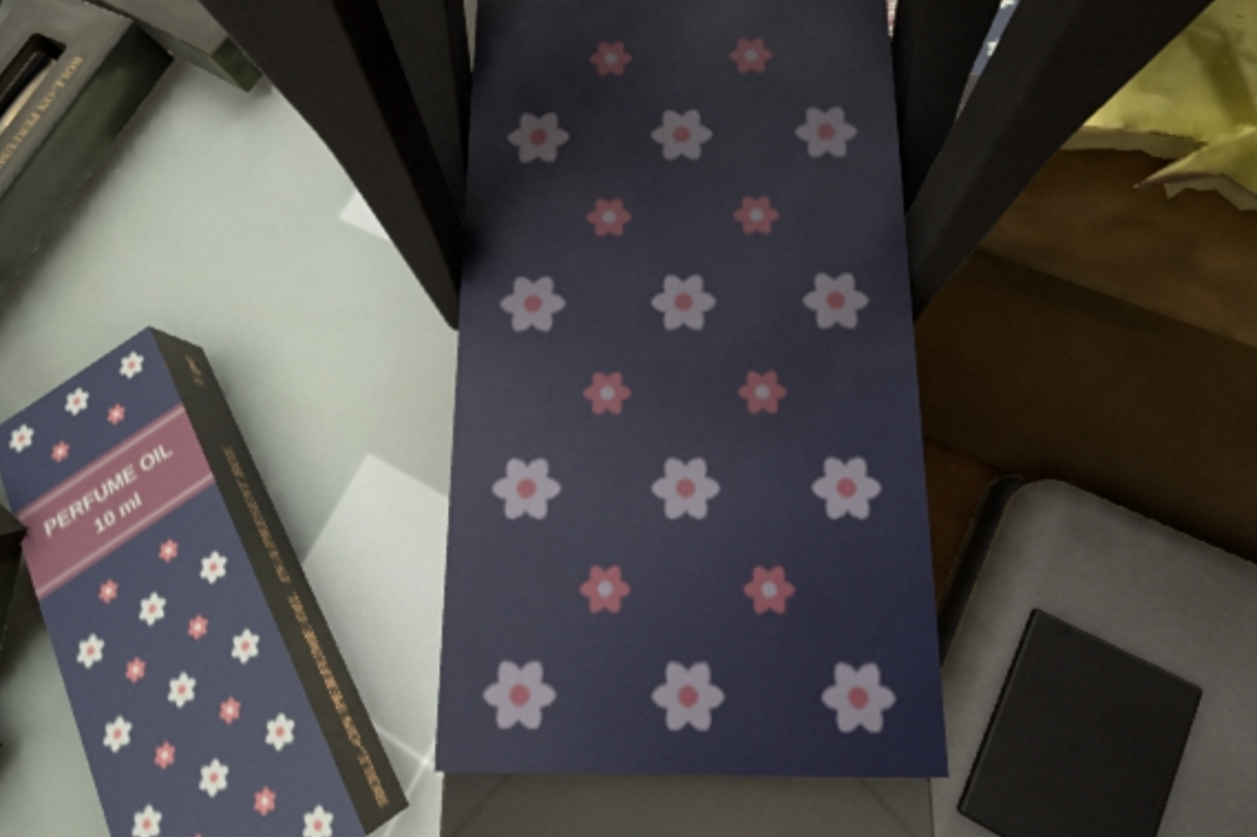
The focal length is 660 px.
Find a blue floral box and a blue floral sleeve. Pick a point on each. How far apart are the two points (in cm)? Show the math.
Blue floral box: pixel (184, 692), depth ~ 17.4 cm
Blue floral sleeve: pixel (688, 330), depth ~ 8.6 cm
Gap in the image plane ~ 15.6 cm
Depth gap = 17.4 - 8.6 = 8.8 cm
Distance = sqrt(gap in the image plane**2 + depth gap**2) = sqrt(15.6**2 + 8.8**2) = 17.9 cm
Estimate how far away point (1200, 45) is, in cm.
33.4
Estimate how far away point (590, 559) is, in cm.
8.1
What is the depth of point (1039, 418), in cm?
66.4
